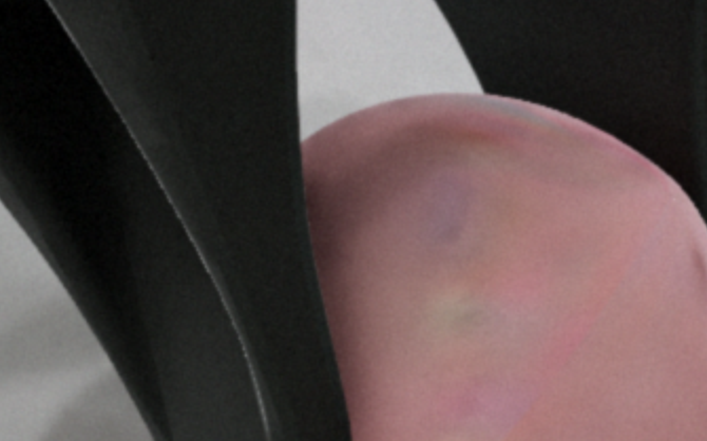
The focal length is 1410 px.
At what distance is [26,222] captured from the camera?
0.15 meters

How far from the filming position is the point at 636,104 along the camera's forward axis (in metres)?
0.18

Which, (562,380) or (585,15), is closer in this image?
(562,380)

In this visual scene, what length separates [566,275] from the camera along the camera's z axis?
144 millimetres

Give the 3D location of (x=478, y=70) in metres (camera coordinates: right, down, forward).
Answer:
(0.018, -0.022, 0.204)

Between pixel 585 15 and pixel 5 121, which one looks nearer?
pixel 5 121

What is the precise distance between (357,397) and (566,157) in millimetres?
36

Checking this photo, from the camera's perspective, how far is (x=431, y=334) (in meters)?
0.14

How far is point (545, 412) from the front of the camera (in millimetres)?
140

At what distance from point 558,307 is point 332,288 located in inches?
0.91

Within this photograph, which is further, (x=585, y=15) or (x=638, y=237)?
(x=585, y=15)

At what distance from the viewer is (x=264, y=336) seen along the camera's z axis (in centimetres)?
13.4

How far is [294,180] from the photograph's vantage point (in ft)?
0.45

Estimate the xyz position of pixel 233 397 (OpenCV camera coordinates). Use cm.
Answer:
(-1.2, 1.8, 14.3)

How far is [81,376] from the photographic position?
21.0 centimetres

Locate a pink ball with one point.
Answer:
(560,256)

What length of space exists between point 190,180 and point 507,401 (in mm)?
38
